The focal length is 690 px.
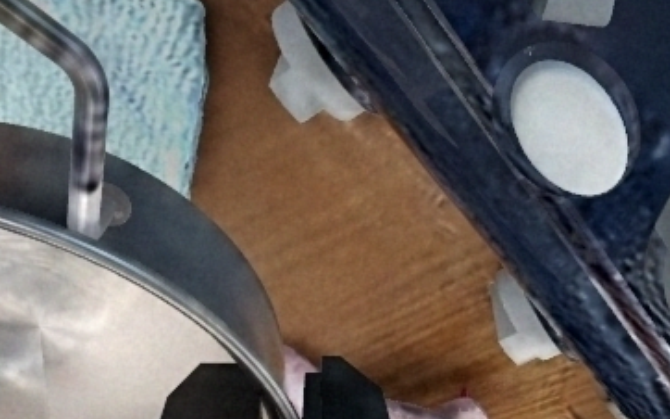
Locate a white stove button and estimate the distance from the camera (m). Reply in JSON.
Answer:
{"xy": [572, 121], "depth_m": 0.119}

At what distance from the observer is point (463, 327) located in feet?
0.727

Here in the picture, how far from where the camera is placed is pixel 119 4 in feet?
0.493

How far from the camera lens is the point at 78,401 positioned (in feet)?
0.448

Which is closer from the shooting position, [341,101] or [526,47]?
[526,47]

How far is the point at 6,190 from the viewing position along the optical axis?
8.4cm

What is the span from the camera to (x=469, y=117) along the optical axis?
12.7 cm

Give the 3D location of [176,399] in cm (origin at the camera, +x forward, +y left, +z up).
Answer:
(9.8, 2.3, -2.7)

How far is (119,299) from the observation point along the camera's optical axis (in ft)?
0.395

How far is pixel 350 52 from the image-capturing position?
0.397 ft

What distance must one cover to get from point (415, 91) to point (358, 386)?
0.174 feet

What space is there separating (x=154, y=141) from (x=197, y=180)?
0.063 feet

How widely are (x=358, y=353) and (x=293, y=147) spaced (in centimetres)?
8.2

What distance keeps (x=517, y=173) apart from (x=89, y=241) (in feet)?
0.282

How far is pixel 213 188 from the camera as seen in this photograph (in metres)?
0.188

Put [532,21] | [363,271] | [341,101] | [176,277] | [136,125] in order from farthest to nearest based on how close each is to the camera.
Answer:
[363,271], [136,125], [341,101], [532,21], [176,277]

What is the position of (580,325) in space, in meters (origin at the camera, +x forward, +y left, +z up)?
(0.160, -0.056, -0.027)

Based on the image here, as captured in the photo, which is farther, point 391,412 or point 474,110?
point 391,412
